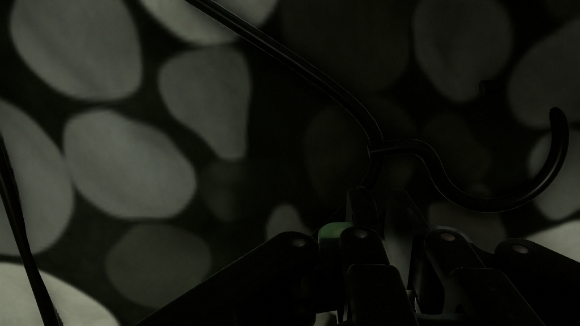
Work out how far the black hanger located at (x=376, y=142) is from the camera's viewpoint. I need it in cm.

17

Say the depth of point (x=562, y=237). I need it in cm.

18

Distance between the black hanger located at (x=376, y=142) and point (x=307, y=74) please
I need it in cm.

4

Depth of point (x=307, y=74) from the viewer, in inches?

6

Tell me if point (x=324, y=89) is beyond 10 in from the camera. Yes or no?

no

